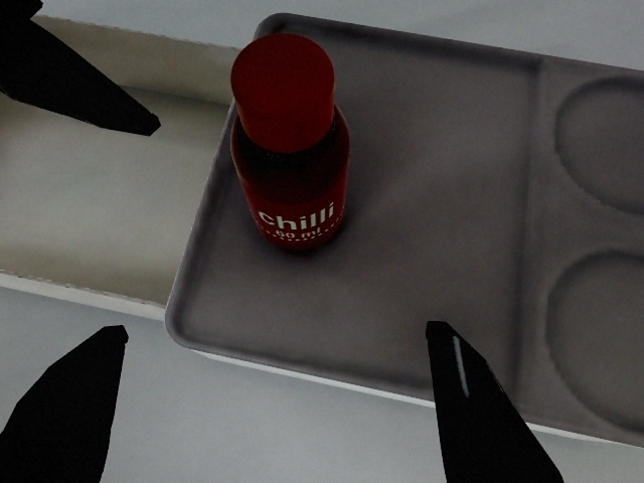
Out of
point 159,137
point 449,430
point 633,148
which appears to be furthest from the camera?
point 159,137

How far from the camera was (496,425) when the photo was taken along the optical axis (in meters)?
0.085

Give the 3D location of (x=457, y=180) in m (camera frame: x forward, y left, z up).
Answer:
(0.240, -0.069, 0.031)

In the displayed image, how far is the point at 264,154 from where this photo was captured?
0.498ft

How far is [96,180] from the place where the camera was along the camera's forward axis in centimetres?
31.5

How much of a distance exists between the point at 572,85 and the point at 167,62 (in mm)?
243

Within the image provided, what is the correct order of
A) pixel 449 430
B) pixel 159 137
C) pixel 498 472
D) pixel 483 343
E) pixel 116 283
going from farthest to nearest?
pixel 159 137 → pixel 116 283 → pixel 483 343 → pixel 449 430 → pixel 498 472

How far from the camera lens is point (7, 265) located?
29.5cm

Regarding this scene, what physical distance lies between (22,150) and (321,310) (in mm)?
250

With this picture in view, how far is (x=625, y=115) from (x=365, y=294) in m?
0.172

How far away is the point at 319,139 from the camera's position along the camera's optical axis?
0.149m

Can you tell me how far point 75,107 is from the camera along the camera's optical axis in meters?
0.134

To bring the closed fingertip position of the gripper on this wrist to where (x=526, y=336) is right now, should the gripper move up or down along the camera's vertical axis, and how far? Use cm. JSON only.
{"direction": "down", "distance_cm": 1.9}

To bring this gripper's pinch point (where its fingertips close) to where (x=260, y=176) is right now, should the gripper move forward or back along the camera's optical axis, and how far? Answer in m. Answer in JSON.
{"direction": "forward", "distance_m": 0.036}

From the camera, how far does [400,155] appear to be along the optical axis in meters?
0.244

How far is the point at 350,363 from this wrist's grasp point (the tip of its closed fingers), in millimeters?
95

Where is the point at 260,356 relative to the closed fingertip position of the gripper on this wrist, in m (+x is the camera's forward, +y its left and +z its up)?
(0.084, 0.016, -0.027)

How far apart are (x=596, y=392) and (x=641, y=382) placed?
0.021 metres

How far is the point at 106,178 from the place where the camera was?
0.316 meters

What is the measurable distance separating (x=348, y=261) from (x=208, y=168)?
0.142 meters

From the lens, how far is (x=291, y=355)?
21.0 centimetres

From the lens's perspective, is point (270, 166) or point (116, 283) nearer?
point (270, 166)

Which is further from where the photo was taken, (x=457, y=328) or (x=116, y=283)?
(x=116, y=283)

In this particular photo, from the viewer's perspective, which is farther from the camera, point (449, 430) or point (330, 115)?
point (330, 115)

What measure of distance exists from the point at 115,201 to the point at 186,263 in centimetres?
12.1

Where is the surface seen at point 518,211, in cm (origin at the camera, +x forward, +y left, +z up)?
(23.4, -9.8, 1.5)

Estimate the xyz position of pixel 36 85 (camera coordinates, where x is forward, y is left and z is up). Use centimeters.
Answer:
(12.3, 7.5, 4.1)
